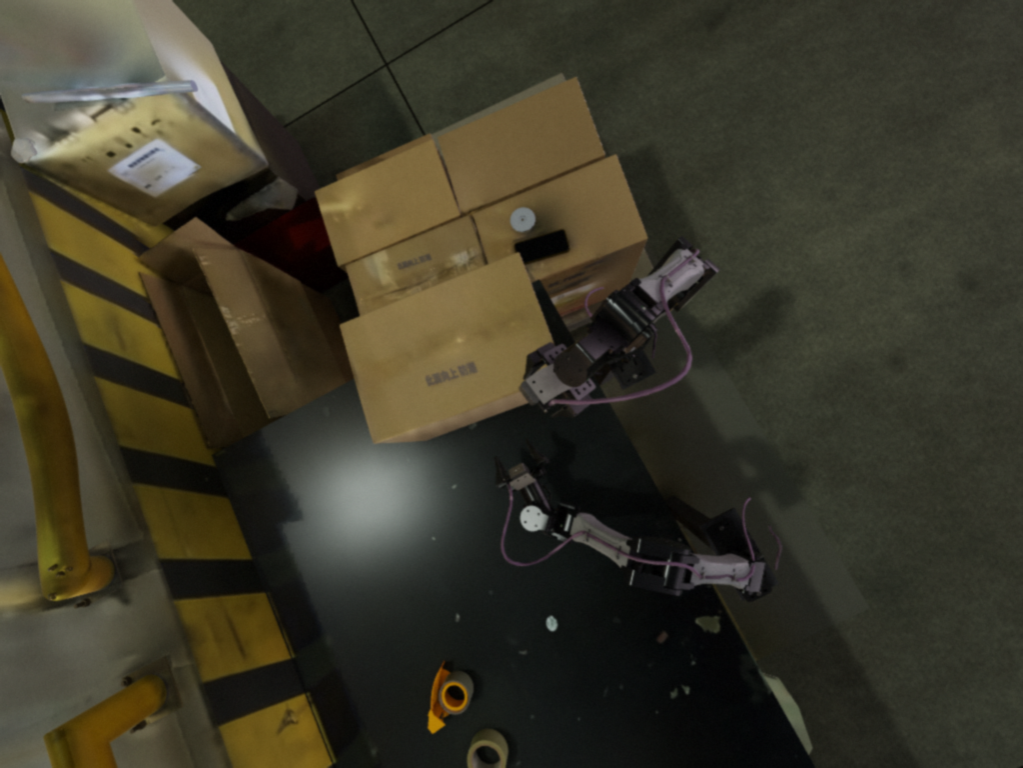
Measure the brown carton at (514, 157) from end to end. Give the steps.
True span ≈ 48.6 cm
Opposite edges: (452, 185), (593, 123)
Span in pixels = sqrt((593 - 452)^2 + (185 - 123)^2) = 154 px
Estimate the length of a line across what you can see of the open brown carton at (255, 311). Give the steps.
True span ≈ 58.6 cm
Opposite edges: (169, 350), (303, 290)
Span in pixels = sqrt((303 - 169)^2 + (350 - 290)^2) = 147 px
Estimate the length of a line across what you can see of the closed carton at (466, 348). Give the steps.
True span ≈ 44.4 cm
Opposite edges: (357, 390), (545, 319)
Span in pixels = sqrt((545 - 357)^2 + (390 - 319)^2) = 201 px
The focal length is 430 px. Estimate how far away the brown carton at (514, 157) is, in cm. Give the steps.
Depth = focal length * true span / span in pixels = 430 * 48.6 / 154 = 135.7 cm
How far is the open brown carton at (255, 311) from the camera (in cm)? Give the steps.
Depth = focal length * true span / span in pixels = 430 * 58.6 / 147 = 171.4 cm
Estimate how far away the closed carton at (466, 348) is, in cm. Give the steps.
Depth = focal length * true span / span in pixels = 430 * 44.4 / 201 = 95.0 cm
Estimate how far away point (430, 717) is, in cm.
113.0
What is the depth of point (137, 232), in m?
1.541
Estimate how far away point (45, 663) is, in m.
1.062
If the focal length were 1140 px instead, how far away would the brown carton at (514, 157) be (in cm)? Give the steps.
Depth = focal length * true span / span in pixels = 1140 * 48.6 / 154 = 359.8 cm
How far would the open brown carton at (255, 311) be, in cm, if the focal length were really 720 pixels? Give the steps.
Depth = focal length * true span / span in pixels = 720 * 58.6 / 147 = 287.0 cm
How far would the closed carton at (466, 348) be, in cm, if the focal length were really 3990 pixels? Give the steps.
Depth = focal length * true span / span in pixels = 3990 * 44.4 / 201 = 881.4 cm
